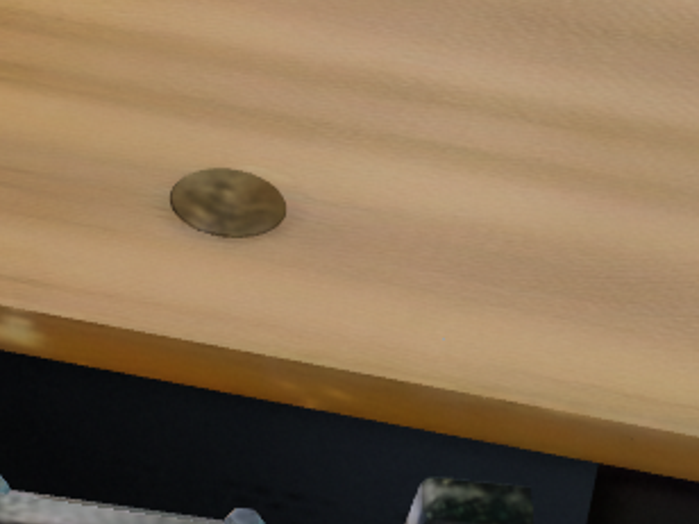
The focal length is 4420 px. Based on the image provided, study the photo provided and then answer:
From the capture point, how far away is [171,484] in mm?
1905

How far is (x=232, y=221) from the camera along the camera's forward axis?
1.91 meters

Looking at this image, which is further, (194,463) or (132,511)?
(194,463)

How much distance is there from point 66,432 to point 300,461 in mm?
102

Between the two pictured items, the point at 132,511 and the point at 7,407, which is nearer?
the point at 132,511

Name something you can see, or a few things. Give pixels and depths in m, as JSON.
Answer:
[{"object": "brown disc", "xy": [264, 205], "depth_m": 1.918}]

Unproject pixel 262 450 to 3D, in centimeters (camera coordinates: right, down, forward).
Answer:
(-3.7, 8.0, 188.8)

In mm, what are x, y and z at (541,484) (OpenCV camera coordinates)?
(81, 94, 1876)

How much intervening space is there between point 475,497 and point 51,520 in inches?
5.23

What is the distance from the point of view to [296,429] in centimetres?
187.9

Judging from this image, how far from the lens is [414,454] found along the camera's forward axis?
1.88 metres

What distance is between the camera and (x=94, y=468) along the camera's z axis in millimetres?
1907

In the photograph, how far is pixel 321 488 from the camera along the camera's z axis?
189.5cm

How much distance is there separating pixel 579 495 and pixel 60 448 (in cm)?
22.5

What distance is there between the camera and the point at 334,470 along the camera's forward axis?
188.8cm

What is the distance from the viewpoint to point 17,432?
1901 millimetres

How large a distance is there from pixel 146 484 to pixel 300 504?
67 mm

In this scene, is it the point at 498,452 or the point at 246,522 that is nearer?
the point at 246,522
